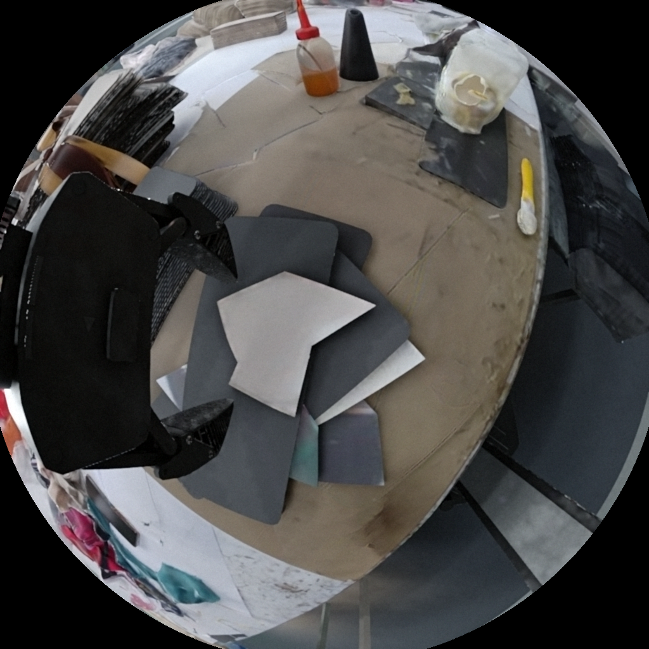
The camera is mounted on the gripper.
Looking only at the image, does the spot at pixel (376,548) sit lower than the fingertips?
Yes.
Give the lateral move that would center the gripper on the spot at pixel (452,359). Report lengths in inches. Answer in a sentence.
The sideways correction needed to align the end effector with the spot at pixel (452,359) is 7.3 inches to the right.
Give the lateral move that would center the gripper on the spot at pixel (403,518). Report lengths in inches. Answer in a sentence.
The sideways correction needed to align the end effector with the spot at pixel (403,518) is 6.1 inches to the right.
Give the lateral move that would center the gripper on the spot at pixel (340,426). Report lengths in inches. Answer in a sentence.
The sideways correction needed to align the end effector with the spot at pixel (340,426) is 3.4 inches to the right.
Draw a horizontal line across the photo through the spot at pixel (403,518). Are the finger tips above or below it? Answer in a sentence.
In the photo, the finger tips are above the spot at pixel (403,518).
